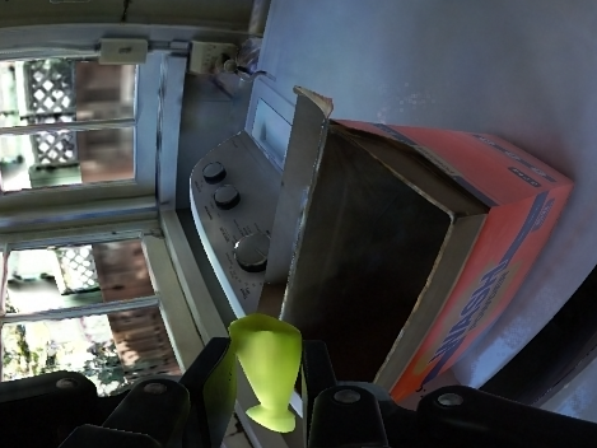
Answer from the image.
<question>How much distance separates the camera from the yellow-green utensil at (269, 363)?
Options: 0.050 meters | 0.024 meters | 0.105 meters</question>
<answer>0.105 meters</answer>
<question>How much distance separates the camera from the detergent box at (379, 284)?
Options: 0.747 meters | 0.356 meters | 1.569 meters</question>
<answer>0.356 meters</answer>
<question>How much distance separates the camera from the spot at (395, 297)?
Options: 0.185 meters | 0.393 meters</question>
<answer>0.393 meters</answer>
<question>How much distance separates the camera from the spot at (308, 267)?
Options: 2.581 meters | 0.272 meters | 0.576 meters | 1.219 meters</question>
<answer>0.272 meters</answer>
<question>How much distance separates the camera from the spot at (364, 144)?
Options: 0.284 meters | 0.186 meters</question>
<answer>0.186 meters</answer>
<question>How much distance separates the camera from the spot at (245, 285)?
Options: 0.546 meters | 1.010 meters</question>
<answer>0.546 meters</answer>
